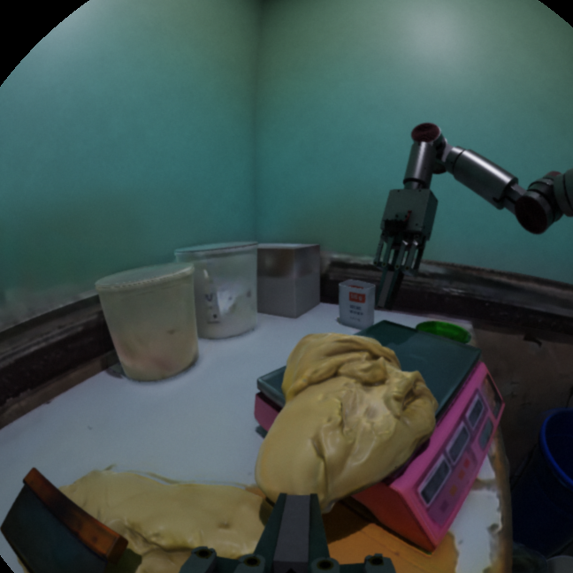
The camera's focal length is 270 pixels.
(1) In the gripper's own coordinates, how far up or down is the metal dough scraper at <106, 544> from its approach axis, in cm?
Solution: Down: 8.6 centimetres.
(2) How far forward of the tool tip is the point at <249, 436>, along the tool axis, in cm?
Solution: 29.1 centimetres.
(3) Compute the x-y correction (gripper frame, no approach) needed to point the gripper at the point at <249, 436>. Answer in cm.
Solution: Left: 9.8 centimetres, down: 3.9 centimetres.
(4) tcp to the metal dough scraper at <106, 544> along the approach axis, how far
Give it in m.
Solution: 0.009 metres.
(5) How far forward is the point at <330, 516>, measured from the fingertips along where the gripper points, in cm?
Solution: 16.1 centimetres.
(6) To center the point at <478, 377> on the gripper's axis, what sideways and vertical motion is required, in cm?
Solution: Right: 29.3 centimetres, up: 5.3 centimetres.
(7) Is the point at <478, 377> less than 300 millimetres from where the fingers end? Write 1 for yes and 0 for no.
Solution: 0
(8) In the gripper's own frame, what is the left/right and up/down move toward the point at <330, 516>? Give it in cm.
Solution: Right: 2.9 centimetres, down: 11.0 centimetres.
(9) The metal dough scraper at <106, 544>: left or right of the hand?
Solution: Left.
